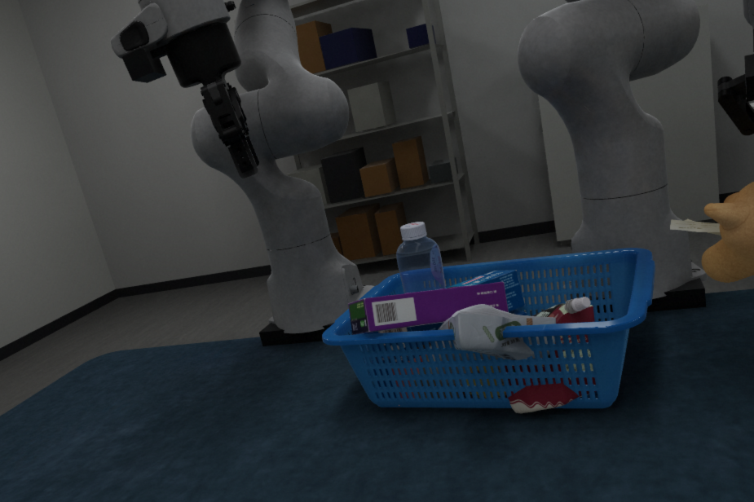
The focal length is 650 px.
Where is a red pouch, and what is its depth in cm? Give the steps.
Location: (543, 400)
Edge pixels: (508, 398), (568, 387)
Apparent size = √((568 - 508)² + (398 - 387)²) = 61 px
Real size ≈ 6.4 cm
Distance from the camera = focal length · real size / apparent size = 650 · 6.4 / 61 = 68.2 cm
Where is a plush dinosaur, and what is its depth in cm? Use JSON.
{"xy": [735, 209], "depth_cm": 60.8}
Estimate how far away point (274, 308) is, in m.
1.125
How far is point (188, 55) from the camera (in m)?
0.702
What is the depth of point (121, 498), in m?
0.722
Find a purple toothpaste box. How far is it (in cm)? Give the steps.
Location: (440, 304)
Edge pixels: (349, 317), (506, 296)
Apparent size = √((506 - 349)² + (317 - 296)²) = 158 px
Real size ≈ 18.5 cm
Distance from the camera = focal length · real size / apparent size = 650 · 18.5 / 158 = 76.1 cm
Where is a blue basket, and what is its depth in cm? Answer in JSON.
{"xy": [629, 265], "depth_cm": 80.2}
